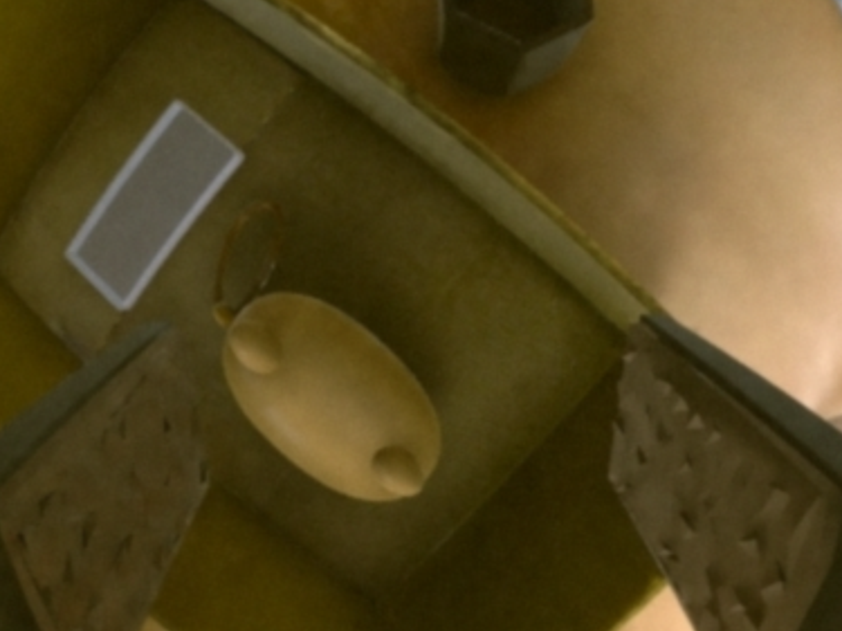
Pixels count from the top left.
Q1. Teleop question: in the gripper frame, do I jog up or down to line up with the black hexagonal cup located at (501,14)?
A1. Up

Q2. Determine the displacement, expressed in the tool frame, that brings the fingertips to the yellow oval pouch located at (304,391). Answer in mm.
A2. Left: 24 millimeters, then down: 19 millimeters, then forward: 50 millimeters

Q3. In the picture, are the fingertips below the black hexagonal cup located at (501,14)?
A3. Yes

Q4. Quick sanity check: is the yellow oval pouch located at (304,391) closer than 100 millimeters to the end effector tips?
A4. Yes

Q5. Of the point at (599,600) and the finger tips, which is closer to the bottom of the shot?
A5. The point at (599,600)

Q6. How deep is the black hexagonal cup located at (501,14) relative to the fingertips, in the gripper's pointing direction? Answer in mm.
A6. Roughly 115 millimeters

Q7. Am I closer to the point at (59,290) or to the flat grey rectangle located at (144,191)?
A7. The flat grey rectangle located at (144,191)

